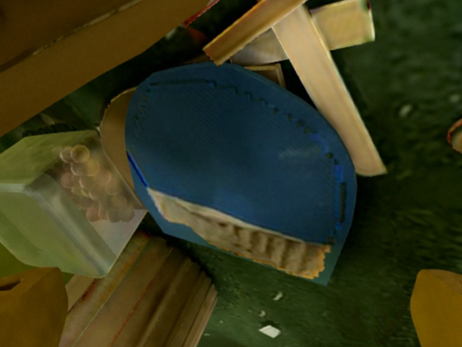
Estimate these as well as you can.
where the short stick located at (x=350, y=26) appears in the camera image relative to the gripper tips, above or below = above
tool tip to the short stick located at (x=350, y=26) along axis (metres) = 0.009
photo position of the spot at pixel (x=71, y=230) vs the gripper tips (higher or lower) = higher
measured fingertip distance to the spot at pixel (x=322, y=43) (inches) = 2.5
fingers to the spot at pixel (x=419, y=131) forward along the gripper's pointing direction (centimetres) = 1.1
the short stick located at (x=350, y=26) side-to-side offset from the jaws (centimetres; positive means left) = -2.2
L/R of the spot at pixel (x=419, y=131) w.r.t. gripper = right
